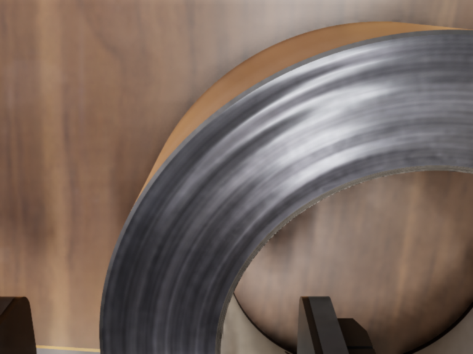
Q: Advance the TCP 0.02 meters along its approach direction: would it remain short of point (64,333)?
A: Yes
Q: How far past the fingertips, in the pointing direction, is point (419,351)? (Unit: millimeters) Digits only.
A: 35
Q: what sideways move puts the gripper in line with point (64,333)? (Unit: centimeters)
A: 3.9 to the left
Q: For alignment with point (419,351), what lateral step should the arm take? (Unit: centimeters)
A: 7.7 to the right
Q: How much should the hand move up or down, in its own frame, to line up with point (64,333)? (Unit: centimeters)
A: 2.7 down
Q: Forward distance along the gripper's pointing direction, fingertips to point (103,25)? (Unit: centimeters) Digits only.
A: 3.8
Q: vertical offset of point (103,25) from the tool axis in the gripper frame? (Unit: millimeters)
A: 70 up
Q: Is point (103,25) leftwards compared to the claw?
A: Yes
